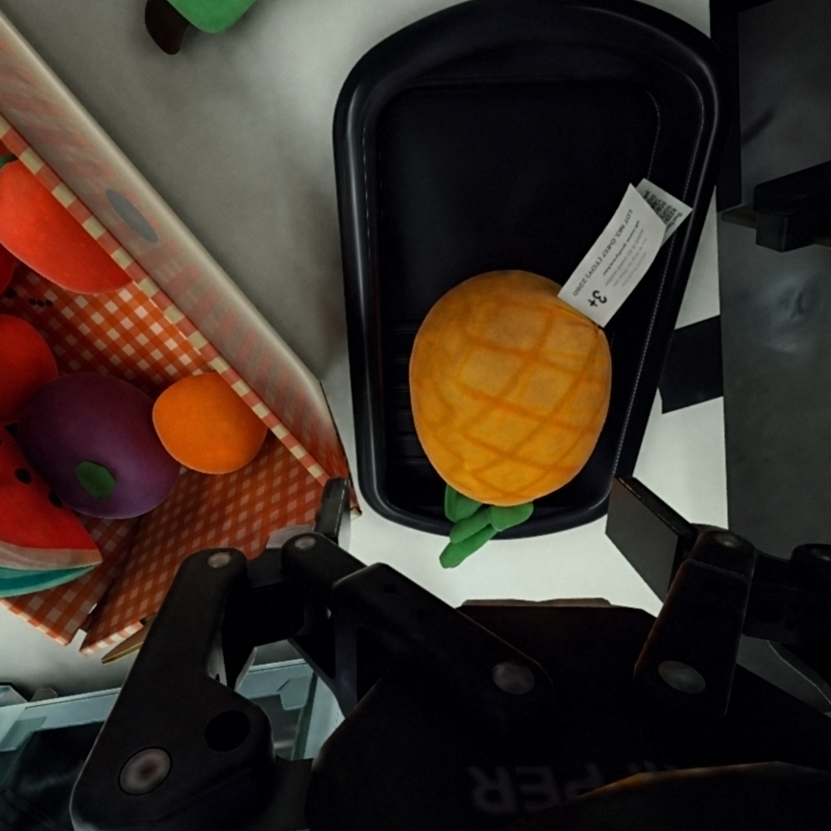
**Question:** For a straight-on approach to the large fruit plush toy located at (530, 335), what lateral and vertical repositioning does the gripper need first? Answer in cm. Answer in JSON. Positive means right and down.
**Answer:** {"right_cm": 2.1, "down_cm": -5.1}

**Question:** Would you say the plush plum is left or right of the gripper? Answer in JSON.
**Answer:** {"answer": "left"}

**Question:** I want to know how far the large fruit plush toy located at (530, 335) is from the camera. Answer in cm. Answer in JSON.
**Answer:** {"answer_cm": 17.2}

**Question:** The plush plum: how far in front of the fingers, along the direction the hand points? Answer in cm. Answer in JSON.
**Answer:** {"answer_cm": 5.4}

**Question:** Need to align with the surface at (45, 110): what's my horizontal and vertical correction? Answer in cm. Answer in JSON. Use signs: + is right and down.
**Answer:** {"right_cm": -13.8, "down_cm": -12.2}

